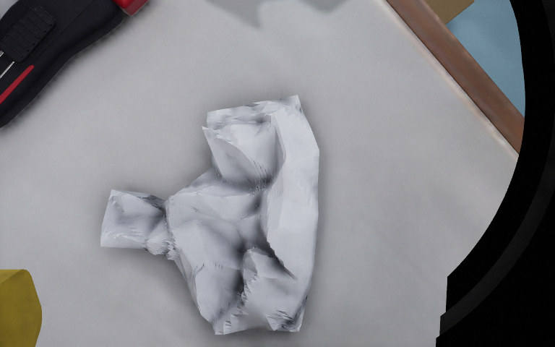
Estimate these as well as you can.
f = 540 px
How far do you reckon pixel column 422, row 254 is from the white crumpled packing paper at column 263, row 267?
A. 0.057 meters B. 0.088 meters C. 0.136 meters D. 0.209 meters
Answer: B.
Give the depth of pixel column 134, row 123 relative to the camera.
A. 0.159 meters B. 0.279 meters
Answer: B.
Can you tell how far the white crumpled packing paper at column 263, row 267 is from the camera?
A. 0.257 meters B. 0.556 meters
Answer: A.
Please give distance of pixel column 441, row 187 from pixel column 82, row 92.
A. 0.275 meters B. 0.192 meters
Answer: B.
Pixel column 430, row 19 is how far from the camera?
A. 0.282 meters B. 0.486 meters C. 0.164 meters
Answer: A.
